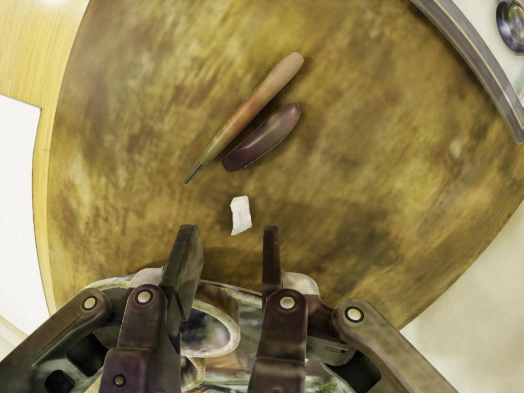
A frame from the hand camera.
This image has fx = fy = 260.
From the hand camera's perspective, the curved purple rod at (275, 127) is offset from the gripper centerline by 4.6 cm up.
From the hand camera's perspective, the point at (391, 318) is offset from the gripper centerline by 12.7 cm down.
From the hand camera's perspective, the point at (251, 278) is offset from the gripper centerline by 6.4 cm down.
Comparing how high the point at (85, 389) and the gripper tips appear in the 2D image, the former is lower.
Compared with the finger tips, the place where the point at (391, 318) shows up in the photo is lower.
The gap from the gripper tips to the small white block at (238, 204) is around 3.2 cm.
